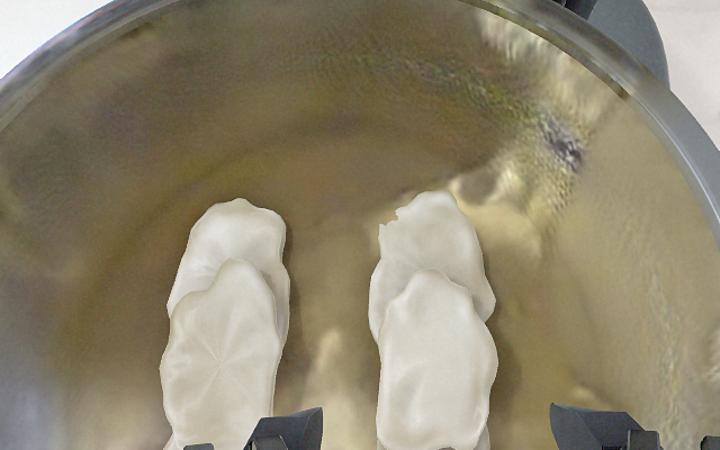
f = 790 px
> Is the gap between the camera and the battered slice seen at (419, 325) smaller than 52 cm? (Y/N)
Y
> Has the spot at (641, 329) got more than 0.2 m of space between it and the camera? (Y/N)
Y
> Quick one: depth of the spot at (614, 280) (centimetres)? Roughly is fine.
I'd estimate 31 cm.
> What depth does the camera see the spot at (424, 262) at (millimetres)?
The camera is 335 mm from the spot at (424, 262).
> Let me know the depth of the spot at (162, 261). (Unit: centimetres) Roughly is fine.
About 35 cm from the camera.
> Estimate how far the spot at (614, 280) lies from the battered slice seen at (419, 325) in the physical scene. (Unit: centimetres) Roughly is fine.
Roughly 8 cm in a straight line.
